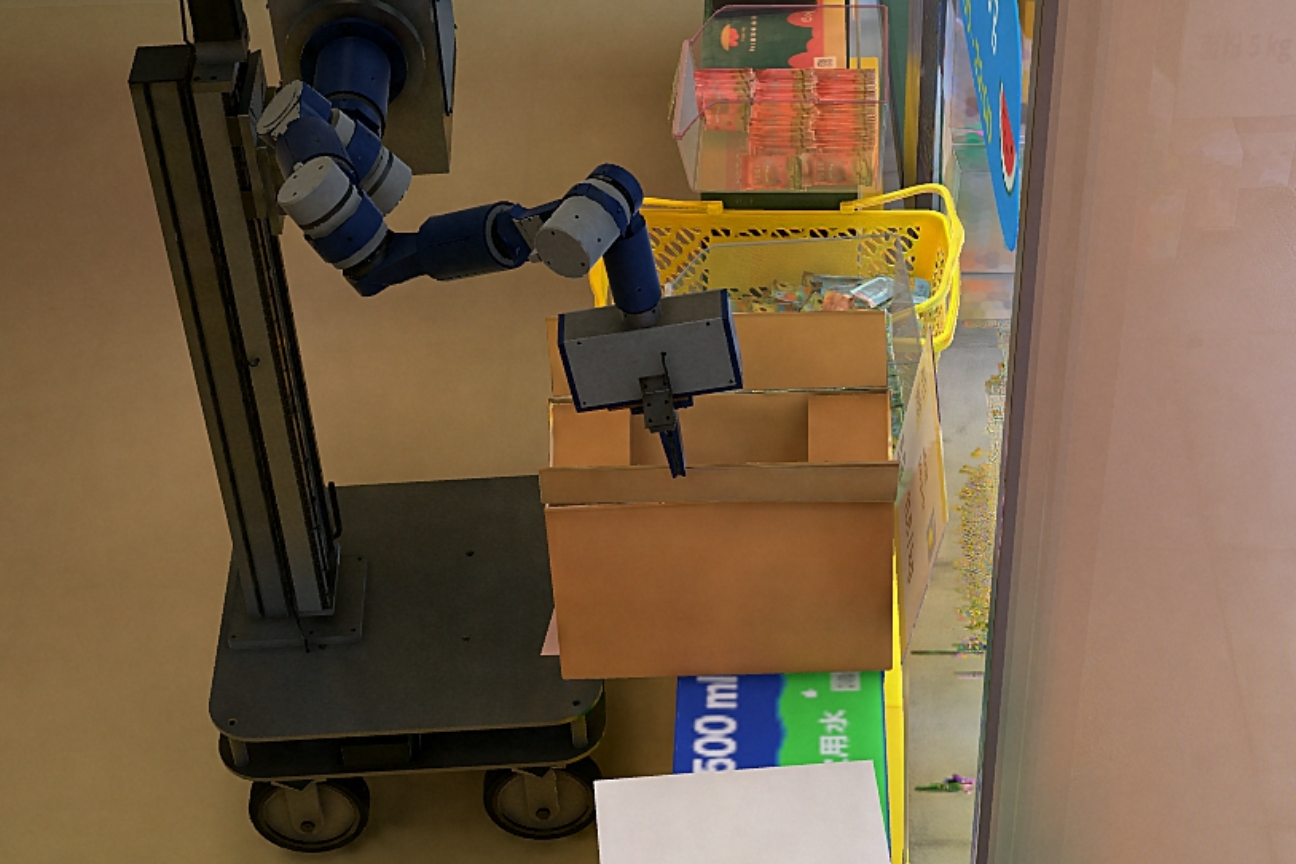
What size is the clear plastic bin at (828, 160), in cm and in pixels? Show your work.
Physical size ≈ 31.4 cm
Edge pixels: (669, 98), (887, 98)
Size in pixels = 887 − 669 = 218 px
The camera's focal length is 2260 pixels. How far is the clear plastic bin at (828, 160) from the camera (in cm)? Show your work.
Depth = focal length × physical size / size in pixels = 2260 × 31.4 / 218 = 325.5 cm
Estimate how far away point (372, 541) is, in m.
3.402
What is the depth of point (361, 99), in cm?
240.6
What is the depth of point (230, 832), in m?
3.454
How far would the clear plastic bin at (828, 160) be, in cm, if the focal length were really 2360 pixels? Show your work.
Depth = focal length × physical size / size in pixels = 2360 × 31.4 / 218 = 339.9 cm
